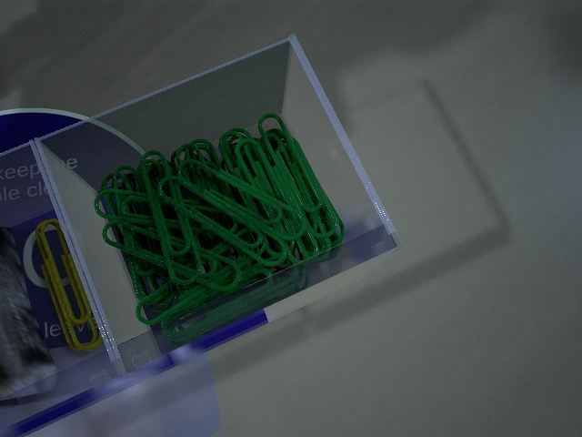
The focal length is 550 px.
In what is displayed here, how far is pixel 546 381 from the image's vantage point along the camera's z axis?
0.20m

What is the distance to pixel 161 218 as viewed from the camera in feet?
0.61

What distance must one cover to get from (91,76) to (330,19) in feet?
0.33

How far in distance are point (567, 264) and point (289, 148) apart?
0.11 m

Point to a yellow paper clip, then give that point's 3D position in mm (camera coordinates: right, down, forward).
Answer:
(62, 296), at (-81, 28, 194)

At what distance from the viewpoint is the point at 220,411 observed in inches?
7.55

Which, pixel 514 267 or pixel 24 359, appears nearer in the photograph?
pixel 24 359

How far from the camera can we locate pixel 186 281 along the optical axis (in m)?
0.18

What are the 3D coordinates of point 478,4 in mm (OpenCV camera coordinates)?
(80, -91, 233)

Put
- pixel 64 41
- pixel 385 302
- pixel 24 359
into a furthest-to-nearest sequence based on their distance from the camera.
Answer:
pixel 64 41, pixel 385 302, pixel 24 359

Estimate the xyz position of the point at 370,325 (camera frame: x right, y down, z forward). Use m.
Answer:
(0.029, 0.039, 0.200)

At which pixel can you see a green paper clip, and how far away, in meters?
[225, 177], 0.191 meters

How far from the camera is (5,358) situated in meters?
0.17

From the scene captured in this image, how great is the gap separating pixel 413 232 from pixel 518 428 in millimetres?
78

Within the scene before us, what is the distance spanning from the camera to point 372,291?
0.20 m

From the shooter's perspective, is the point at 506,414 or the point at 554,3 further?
the point at 554,3

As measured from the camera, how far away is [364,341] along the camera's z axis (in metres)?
0.20

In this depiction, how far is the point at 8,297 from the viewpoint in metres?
0.19

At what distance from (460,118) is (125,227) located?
13.7cm
